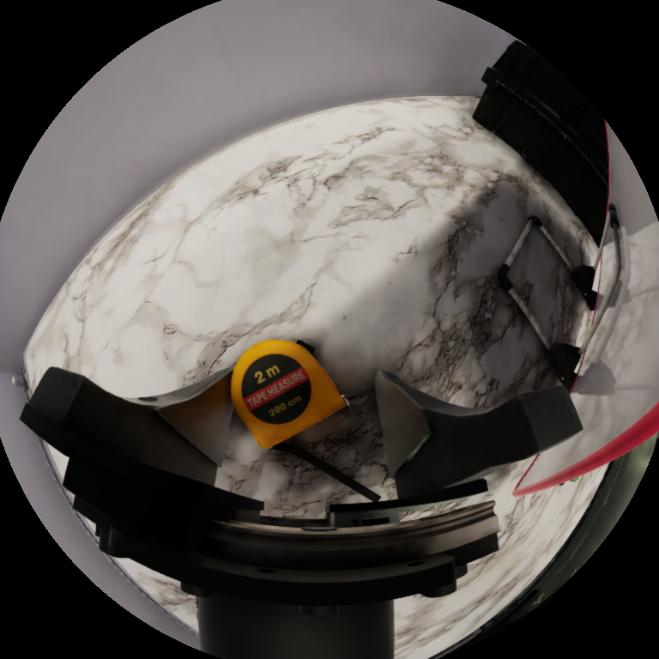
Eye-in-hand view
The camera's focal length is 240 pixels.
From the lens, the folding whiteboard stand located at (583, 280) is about 183 mm away.
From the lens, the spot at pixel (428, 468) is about 75 mm away.
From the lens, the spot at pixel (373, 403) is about 152 mm away.
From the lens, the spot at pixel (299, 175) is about 190 mm away.
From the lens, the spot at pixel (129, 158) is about 130 mm away.
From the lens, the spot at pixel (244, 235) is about 172 mm away.
